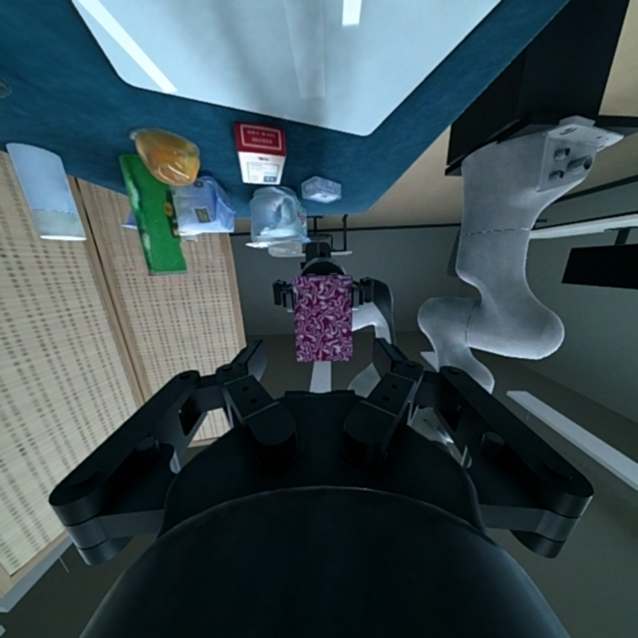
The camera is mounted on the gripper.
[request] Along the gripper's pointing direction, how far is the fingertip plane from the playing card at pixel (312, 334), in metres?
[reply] ~0.046 m
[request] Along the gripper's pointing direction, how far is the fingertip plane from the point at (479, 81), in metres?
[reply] ~0.153 m
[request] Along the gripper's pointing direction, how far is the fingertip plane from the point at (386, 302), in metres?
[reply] ~0.255 m
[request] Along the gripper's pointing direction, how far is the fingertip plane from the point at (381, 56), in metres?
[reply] ~0.112 m
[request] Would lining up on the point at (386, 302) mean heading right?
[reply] yes
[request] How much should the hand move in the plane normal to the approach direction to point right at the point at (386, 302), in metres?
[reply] 0.139 m right, then 0.021 m down
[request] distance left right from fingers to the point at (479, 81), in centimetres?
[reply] 18.3 cm right
